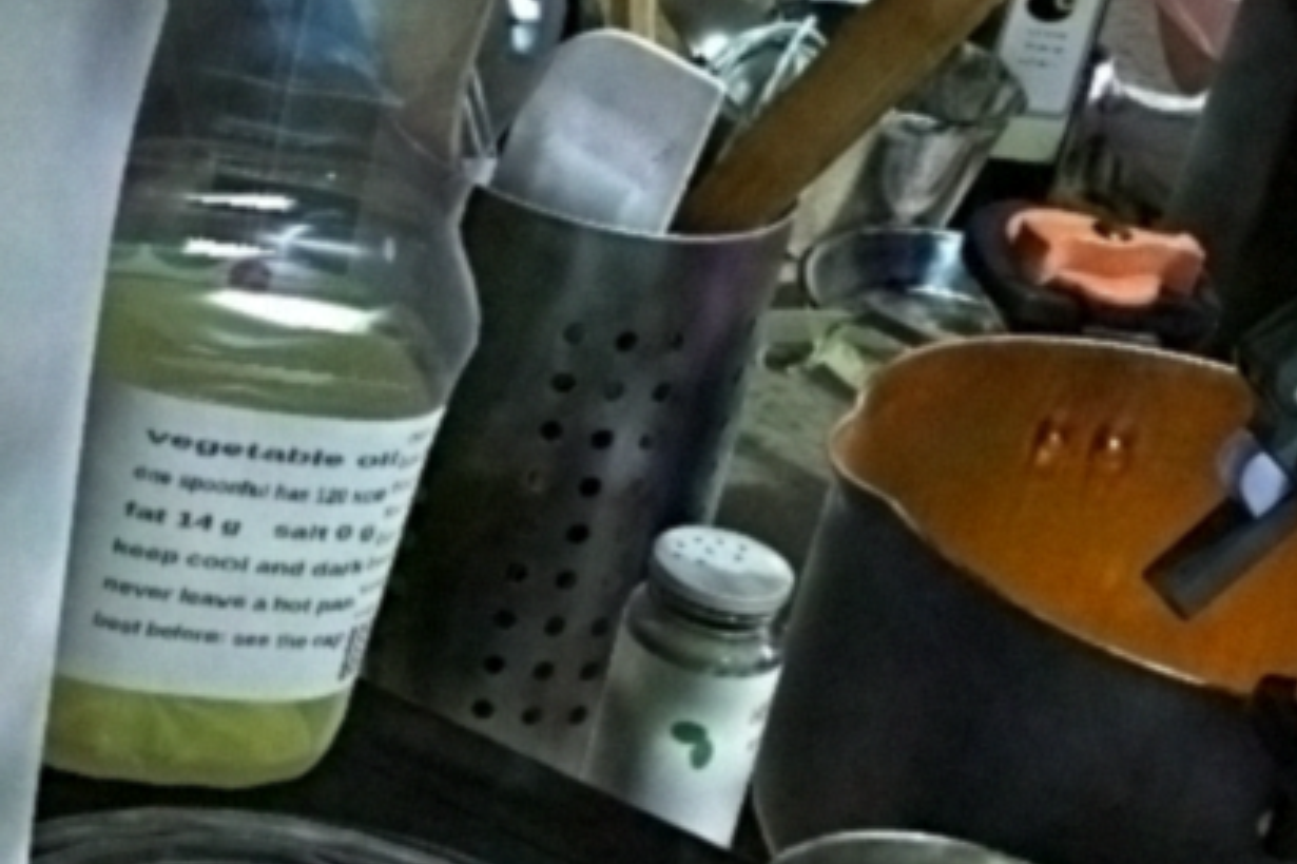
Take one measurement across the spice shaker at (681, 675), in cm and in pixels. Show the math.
True size ≈ 4.6 cm
Opposite edges: (610, 655), (771, 702)
Size in pixels = √((771 - 610)² + (702 - 655)²) = 168 px
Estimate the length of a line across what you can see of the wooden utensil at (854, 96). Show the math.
True size ≈ 2.4 cm
Opposite edges: (816, 56), (879, 121)
Size in pixels = √((879 - 816)² + (121 - 56)²) = 91 px
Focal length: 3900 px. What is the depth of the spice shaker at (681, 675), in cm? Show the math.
Distance from the camera = focal length × true size / size in pixels = 3900 × 4.6 / 168 = 106.8 cm
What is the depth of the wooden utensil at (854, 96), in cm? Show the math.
Distance from the camera = focal length × true size / size in pixels = 3900 × 2.4 / 91 = 102.9 cm
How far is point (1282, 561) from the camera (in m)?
1.241
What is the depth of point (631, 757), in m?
1.077
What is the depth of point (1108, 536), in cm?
124.4
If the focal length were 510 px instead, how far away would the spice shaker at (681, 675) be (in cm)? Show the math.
Distance from the camera = focal length × true size / size in pixels = 510 × 4.6 / 168 = 14.0 cm
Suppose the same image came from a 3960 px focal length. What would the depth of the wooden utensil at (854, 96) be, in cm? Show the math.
Distance from the camera = focal length × true size / size in pixels = 3960 × 2.4 / 91 = 104.4 cm
